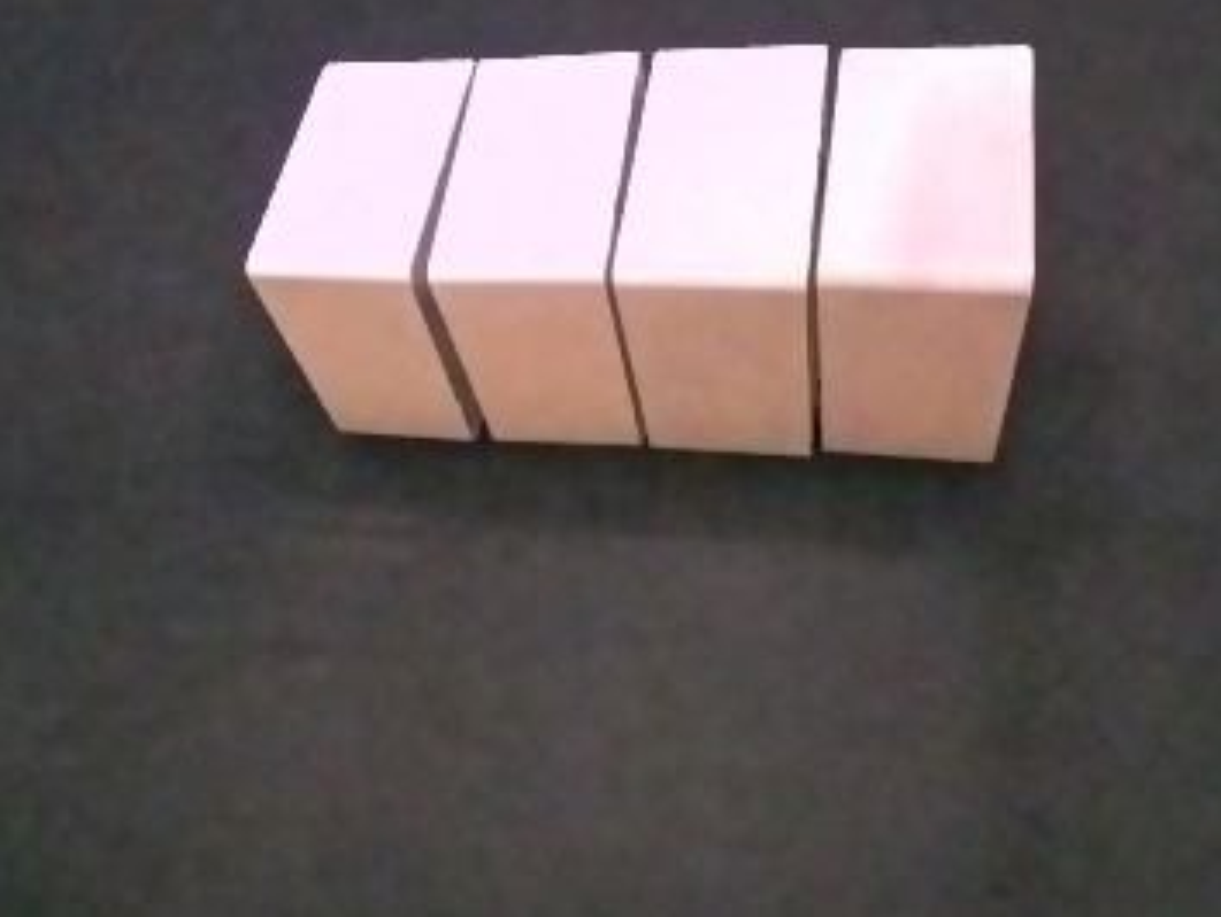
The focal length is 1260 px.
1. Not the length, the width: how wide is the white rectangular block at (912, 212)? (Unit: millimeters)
approx. 21mm
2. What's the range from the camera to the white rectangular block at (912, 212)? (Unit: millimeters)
approx. 136mm
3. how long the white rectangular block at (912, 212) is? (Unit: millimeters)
approx. 49mm
